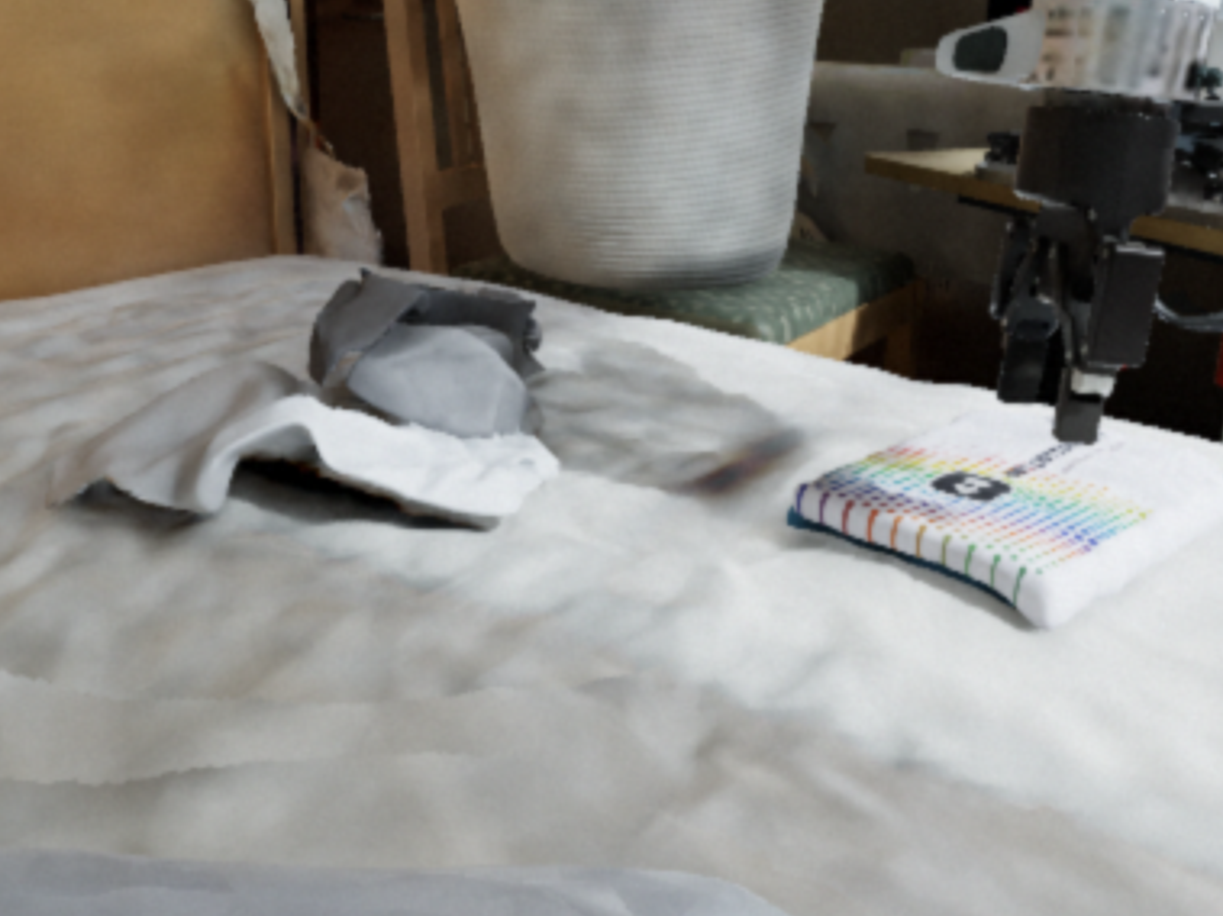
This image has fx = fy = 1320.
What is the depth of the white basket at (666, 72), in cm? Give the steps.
True size ≈ 35.1 cm
Edges: (478, 109), (806, 109)
Apparent size = 806 − 478 = 328 px
Distance = focal length × true size ÷ apparent size = 1320 × 35.1 ÷ 328 = 141.3 cm
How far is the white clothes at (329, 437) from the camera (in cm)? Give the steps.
True size ≈ 27.8 cm
Edges: (94, 435), (538, 440)
Apparent size = √((538 − 94)² + (440 − 435)²) = 444 px
Distance = focal length × true size ÷ apparent size = 1320 × 27.8 ÷ 444 = 82.6 cm
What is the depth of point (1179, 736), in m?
0.595
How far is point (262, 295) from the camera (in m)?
1.258
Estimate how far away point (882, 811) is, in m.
0.537
